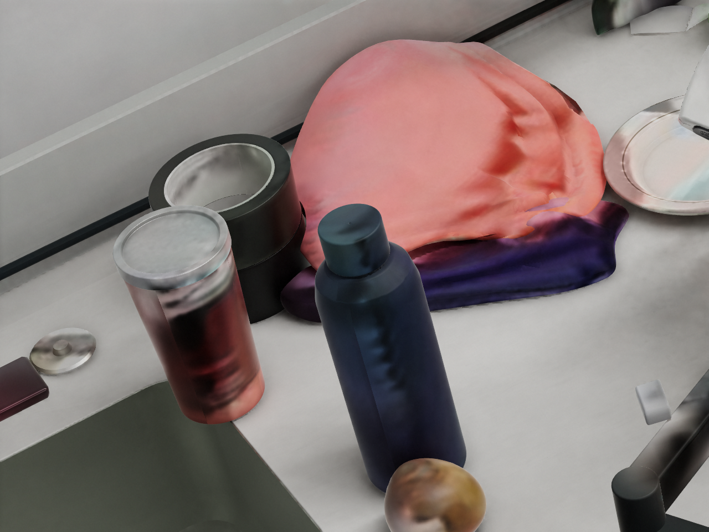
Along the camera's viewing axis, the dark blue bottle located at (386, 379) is 164 centimeters out.
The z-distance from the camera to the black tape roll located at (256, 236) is 186 centimeters.
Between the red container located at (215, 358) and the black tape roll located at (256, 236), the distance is 13 centimeters.
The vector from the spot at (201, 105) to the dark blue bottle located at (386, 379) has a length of 45 centimeters.
